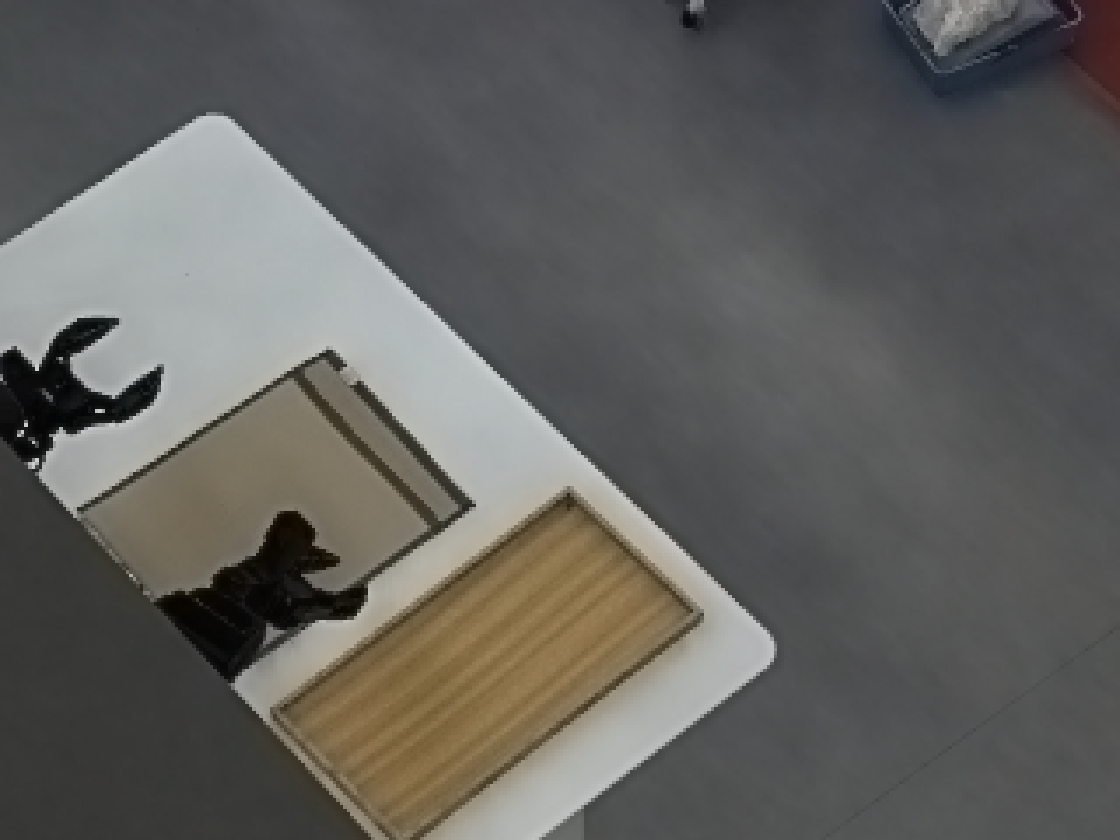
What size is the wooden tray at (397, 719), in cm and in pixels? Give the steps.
Physical span ≈ 48.2 cm
Edge pixels: (343, 773), (626, 556)
Span in pixels = √((626 - 343)² + (773 - 556)²) = 357 px
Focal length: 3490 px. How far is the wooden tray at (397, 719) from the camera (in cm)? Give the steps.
Distance = focal length · physical span / span in pixels = 3490 · 48.2 / 357 = 471.2 cm
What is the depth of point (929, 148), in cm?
591.9
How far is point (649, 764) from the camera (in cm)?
533.0
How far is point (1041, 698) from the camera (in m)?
5.376
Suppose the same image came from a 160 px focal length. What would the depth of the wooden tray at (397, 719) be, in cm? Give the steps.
Distance = focal length · physical span / span in pixels = 160 · 48.2 / 357 = 21.6 cm
